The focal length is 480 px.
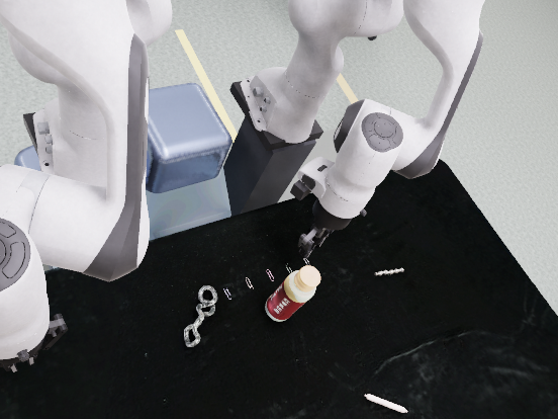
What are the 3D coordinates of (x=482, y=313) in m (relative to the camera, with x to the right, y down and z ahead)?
(0.491, 0.251, 1.160)

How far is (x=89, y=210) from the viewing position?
18.85 inches

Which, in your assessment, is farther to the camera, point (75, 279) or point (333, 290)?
point (333, 290)

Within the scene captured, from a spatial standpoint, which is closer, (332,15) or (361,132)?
(361,132)

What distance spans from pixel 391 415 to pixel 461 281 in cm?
41.2

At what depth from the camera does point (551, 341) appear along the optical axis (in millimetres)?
1192

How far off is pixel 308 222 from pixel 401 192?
31.2 cm

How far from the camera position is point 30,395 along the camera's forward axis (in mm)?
725

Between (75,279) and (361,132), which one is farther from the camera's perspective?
(75,279)

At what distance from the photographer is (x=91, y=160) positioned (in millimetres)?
876

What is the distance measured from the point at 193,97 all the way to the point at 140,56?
2.531 ft

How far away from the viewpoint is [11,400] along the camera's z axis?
28.04 inches

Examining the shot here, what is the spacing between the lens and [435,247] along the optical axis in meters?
1.220

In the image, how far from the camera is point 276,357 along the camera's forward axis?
90.8cm

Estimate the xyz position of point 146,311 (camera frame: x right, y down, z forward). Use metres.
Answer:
(-0.246, 0.188, 0.865)

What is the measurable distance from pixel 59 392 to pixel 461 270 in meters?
0.947

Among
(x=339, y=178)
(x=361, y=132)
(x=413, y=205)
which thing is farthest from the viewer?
(x=413, y=205)

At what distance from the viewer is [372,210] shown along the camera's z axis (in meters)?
1.210

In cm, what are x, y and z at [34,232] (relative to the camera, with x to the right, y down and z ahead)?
(-24.1, 2.3, 46.2)

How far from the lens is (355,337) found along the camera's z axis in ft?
3.268

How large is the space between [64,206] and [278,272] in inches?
23.54

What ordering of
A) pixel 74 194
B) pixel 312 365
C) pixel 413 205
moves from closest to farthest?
pixel 74 194
pixel 312 365
pixel 413 205

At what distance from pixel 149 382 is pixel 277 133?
0.654 metres
